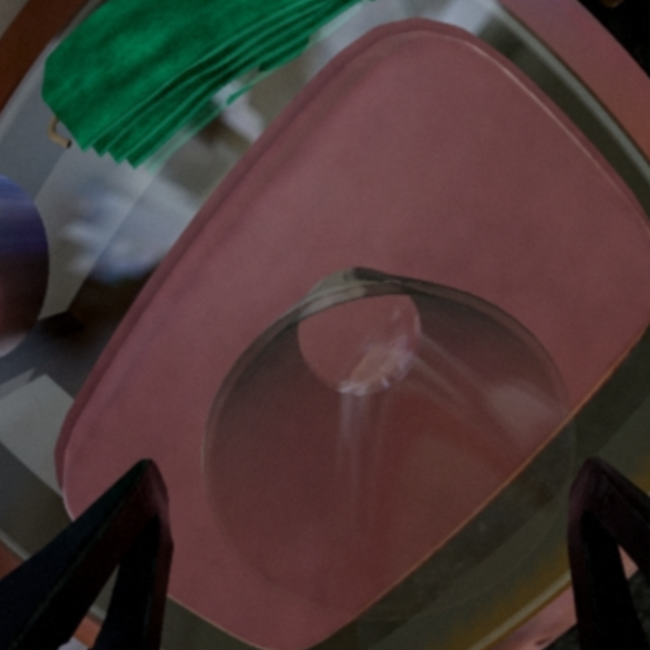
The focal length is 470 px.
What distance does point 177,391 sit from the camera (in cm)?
21.3

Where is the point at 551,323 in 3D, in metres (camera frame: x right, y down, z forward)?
(0.106, -0.003, 0.202)

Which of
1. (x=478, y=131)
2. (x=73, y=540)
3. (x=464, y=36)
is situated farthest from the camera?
(x=464, y=36)

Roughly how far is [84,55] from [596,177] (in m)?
0.27

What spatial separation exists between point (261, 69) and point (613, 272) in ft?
0.67

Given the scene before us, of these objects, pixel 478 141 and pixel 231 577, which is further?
pixel 231 577

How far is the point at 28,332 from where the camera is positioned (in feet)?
0.80

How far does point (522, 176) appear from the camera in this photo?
191 millimetres

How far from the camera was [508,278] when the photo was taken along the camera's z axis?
0.655 feet

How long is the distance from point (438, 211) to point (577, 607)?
0.528ft

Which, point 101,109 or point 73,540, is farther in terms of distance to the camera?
point 101,109

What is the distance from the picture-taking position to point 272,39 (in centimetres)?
21.4

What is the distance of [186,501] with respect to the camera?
22.3 cm

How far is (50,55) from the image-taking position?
21.3 cm

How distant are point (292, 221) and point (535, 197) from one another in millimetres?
110

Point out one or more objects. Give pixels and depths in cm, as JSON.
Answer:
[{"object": "clear drinking glass", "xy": [388, 483], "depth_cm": 12.2}]

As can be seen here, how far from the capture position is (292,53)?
0.22 m

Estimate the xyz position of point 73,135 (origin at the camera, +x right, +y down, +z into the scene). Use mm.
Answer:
(-139, -110, 222)
